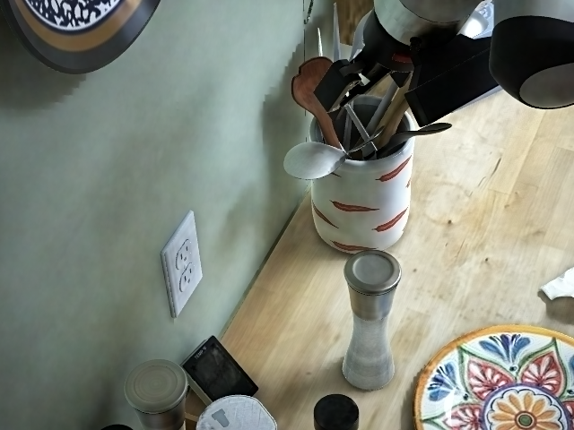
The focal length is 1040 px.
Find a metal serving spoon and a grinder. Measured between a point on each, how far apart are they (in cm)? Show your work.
Metal serving spoon: at (321, 161), depth ~ 122.7 cm
Grinder: at (374, 363), depth ~ 125.5 cm
Gap in the image plane ~ 25.1 cm
Depth gap = 125.5 - 122.7 = 2.8 cm
Straight-line distance = sqrt(gap in the image plane**2 + depth gap**2) = sqrt(25.1**2 + 2.8**2) = 25.3 cm
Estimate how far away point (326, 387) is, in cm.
128.9
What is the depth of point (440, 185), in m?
1.529
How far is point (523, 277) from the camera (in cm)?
140.3
